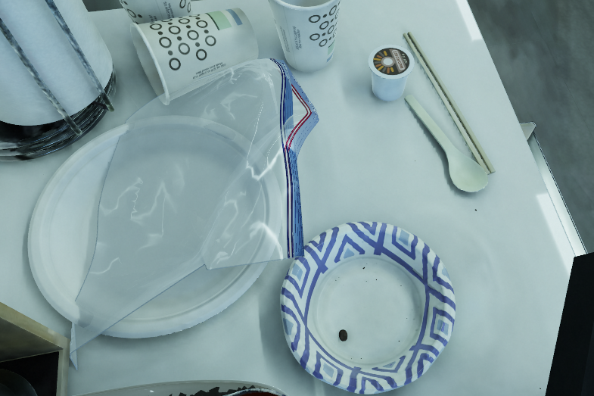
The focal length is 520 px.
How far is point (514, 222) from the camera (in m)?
0.534
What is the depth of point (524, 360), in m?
0.466
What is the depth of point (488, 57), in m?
0.645
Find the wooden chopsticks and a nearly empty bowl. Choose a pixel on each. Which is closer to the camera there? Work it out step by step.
Wooden chopsticks: pixel (477, 147), depth ≈ 57.4 cm
Nearly empty bowl: pixel (376, 266), depth ≈ 50.3 cm
Compare the depths: 50.3 < 57.4
Answer: nearly empty bowl
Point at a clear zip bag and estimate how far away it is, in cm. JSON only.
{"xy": [231, 169], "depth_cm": 45.1}
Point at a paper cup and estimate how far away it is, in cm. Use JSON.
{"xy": [295, 7], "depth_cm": 51.7}
